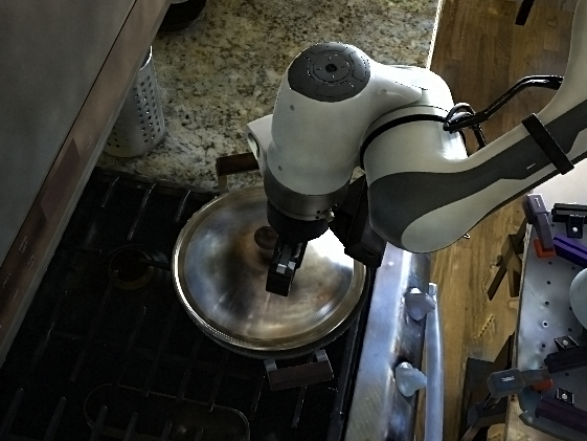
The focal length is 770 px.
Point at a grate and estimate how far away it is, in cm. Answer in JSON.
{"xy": [117, 181], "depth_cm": 123.5}
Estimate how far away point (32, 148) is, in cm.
47.8
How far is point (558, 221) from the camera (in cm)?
136.7
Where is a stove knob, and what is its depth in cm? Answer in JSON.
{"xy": [411, 380], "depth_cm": 109.7}
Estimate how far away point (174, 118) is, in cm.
134.6
